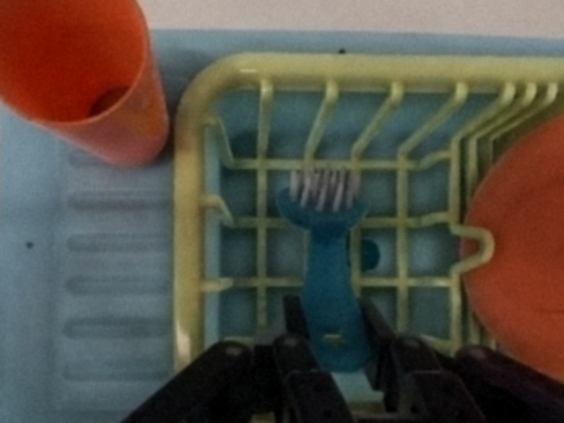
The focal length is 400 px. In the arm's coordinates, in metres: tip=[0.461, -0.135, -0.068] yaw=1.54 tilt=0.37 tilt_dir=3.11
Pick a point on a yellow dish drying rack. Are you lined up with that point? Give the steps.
Yellow dish drying rack: at (558, 74)
Going straight down, the gripper lands at: (312, 310)
Offset right in the picture ≈ 0.082 m
Offset up in the picture ≈ 0.095 m
Picture right, in the arm's axes = (cos(yaw), sin(yaw)) = (cos(1.54), sin(1.54)) = (0.031, 1.000)
Picture up, in the arm's axes = (-sin(yaw), cos(yaw)) = (-1.000, 0.031)
Move = offset right * picture right + offset up * picture up = 0.082 * (0.031, 1.000) + 0.095 * (-1.000, 0.031) = (-0.092, 0.085) m
Target = tip + move = (0.461, -0.135) + (-0.092, 0.085) = (0.369, -0.050) m
Distance to move = sqrt((-0.092)^2 + 0.085^2) = 0.125 m
Lined up (within 0.02 m)? 0.125 >= 0.02, so no
